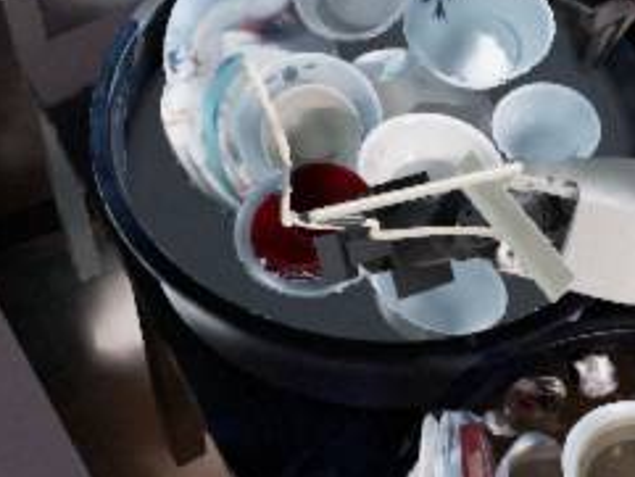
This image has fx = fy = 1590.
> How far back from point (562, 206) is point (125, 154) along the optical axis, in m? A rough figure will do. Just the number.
0.4
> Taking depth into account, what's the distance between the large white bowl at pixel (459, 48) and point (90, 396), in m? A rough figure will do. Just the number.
0.9
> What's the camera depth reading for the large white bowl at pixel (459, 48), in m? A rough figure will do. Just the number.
1.7
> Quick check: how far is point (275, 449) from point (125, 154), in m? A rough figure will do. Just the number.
0.3
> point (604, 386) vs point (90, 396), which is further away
point (90, 396)
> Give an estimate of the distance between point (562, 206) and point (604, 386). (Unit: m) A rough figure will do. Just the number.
0.3
